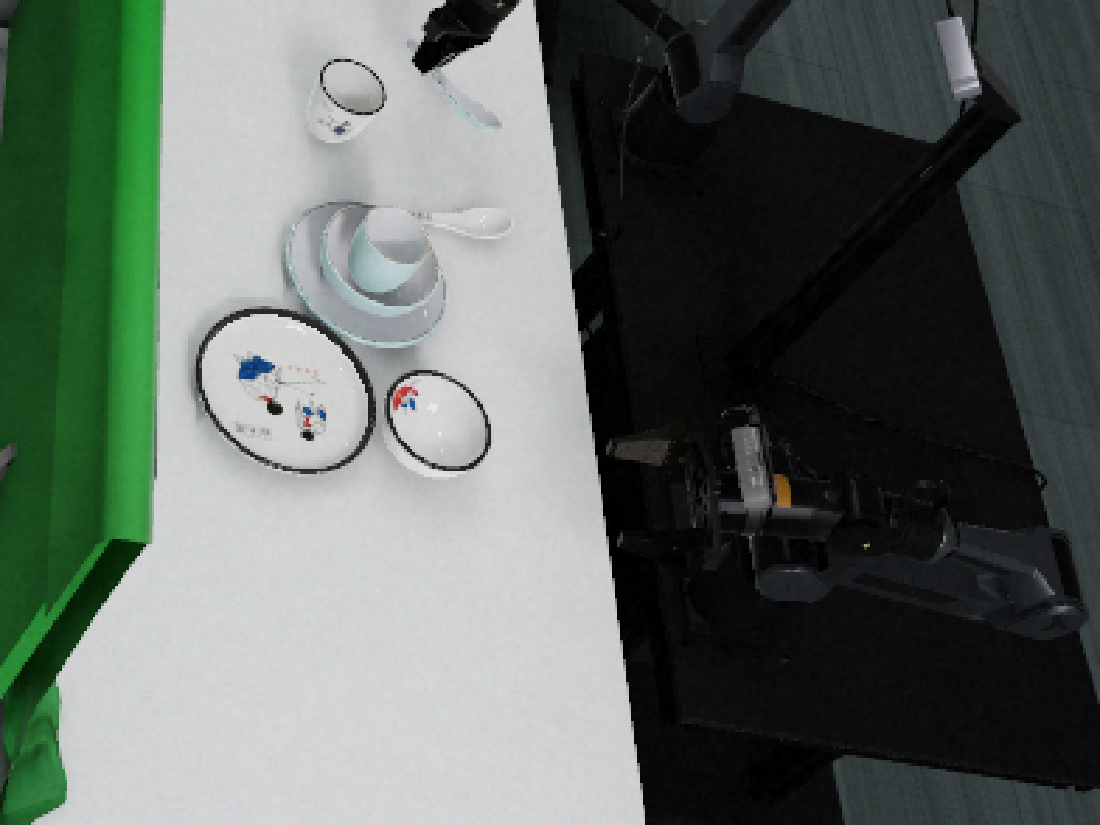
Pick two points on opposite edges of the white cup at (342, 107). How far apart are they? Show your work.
Physical span ≈ 9.2 cm
Endpoints: (325, 141), (364, 64)
Span in pixels = √((364 − 325)² + (141 − 64)²) = 86 px
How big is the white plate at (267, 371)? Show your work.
Physical span ≈ 18.7 cm
Endpoints: (216, 323), (353, 460)
Span in pixels = √((353 − 216)² + (460 − 323)²) = 194 px
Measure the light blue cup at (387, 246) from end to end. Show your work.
Physical span ≈ 9.0 cm
Endpoints: (353, 280), (415, 219)
Span in pixels = √((415 − 353)² + (280 − 219)²) = 87 px
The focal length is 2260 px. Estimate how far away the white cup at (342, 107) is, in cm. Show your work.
Depth = focal length × physical span ÷ span in pixels = 2260 × 9.2 ÷ 86 = 241.8 cm
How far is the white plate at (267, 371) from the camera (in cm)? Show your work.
Depth = focal length × physical span ÷ span in pixels = 2260 × 18.7 ÷ 194 = 217.8 cm
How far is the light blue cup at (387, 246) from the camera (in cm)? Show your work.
Depth = focal length × physical span ÷ span in pixels = 2260 × 9.0 ÷ 87 = 233.8 cm
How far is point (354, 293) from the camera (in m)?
2.252
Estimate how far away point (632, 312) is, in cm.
247.9
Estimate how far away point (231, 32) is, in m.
2.471
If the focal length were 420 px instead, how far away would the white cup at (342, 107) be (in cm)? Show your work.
Depth = focal length × physical span ÷ span in pixels = 420 × 9.2 ÷ 86 = 44.9 cm
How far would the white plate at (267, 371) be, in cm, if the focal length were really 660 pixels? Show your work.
Depth = focal length × physical span ÷ span in pixels = 660 × 18.7 ÷ 194 = 63.6 cm
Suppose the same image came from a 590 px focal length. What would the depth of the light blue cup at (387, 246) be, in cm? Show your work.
Depth = focal length × physical span ÷ span in pixels = 590 × 9.0 ÷ 87 = 61.0 cm
